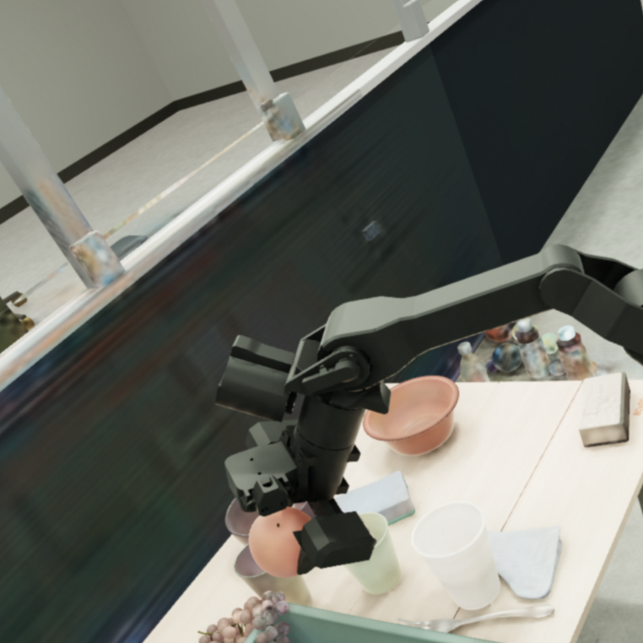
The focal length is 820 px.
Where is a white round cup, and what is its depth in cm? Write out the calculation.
Pixel: (460, 557)
Edge pixels: (432, 509), (497, 594)
Apparent span = sqrt((497 - 432)^2 + (594 - 509)^2) = 107 px
Physical span ≈ 12.6 cm
Depth = focal length * physical span / apparent span = 820 * 12.6 / 107 = 96.6 cm
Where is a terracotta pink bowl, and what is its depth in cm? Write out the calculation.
Pixel: (418, 428)
Edge pixels: (386, 443), (453, 381)
Apparent span = sqrt((453 - 386)^2 + (443 - 381)^2) = 91 px
Physical span ≈ 14.5 cm
Depth = focal length * physical span / apparent span = 820 * 14.5 / 91 = 130.7 cm
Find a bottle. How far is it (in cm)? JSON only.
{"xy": [575, 359], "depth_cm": 200.2}
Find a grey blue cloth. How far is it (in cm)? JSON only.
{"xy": [511, 549], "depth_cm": 101.0}
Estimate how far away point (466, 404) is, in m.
1.33
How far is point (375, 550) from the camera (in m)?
1.00
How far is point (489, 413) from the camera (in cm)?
129.0
